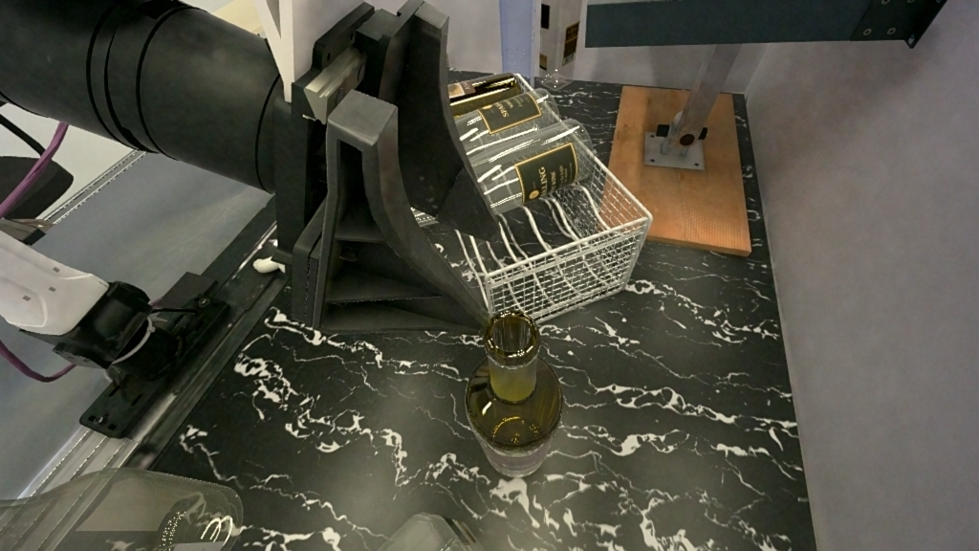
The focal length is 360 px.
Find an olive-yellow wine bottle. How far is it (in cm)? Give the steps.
Pixel: (509, 435)
Edge pixels: (466, 412), (557, 376)
Apparent size = √((557 − 466)² + (412 − 376)²) = 98 px
Real size ≈ 7.0 cm
Depth = focal length × real size ÷ apparent size = 360 × 7.0 ÷ 98 = 25.7 cm
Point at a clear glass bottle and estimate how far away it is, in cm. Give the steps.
Pixel: (557, 152)
Edge pixels: (524, 136), (547, 194)
Apparent size = √((547 − 524)² + (194 − 136)²) = 62 px
Real size ≈ 7.7 cm
Depth = focal length × real size ÷ apparent size = 360 × 7.7 ÷ 62 = 44.7 cm
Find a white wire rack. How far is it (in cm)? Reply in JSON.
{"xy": [641, 235], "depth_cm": 42.7}
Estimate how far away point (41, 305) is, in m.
0.343
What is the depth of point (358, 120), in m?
0.092
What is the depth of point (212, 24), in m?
0.127
